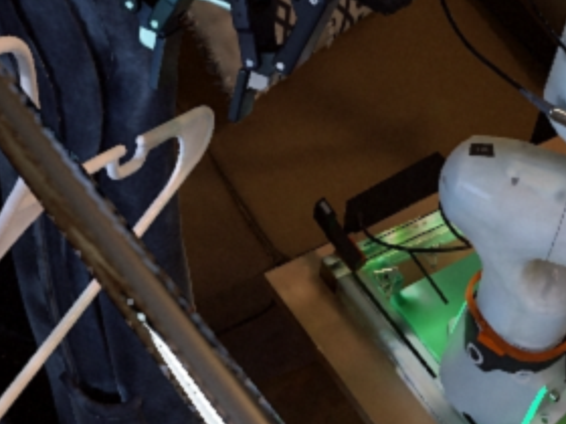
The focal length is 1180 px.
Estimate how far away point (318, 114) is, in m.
2.15
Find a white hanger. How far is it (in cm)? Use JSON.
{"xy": [1, 241], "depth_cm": 56.3}
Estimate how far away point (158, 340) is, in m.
0.41
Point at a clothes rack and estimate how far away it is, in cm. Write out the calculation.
Position in the image: (59, 188)
Edge pixels: (133, 332), (182, 295)
Size in pixels = √((182 - 133)² + (332 - 295)²) = 61 px
Real size ≈ 2.2 cm
Distance from the camera = focal length × real size / size in pixels = 1180 × 2.2 / 61 = 42.6 cm
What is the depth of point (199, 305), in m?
1.88
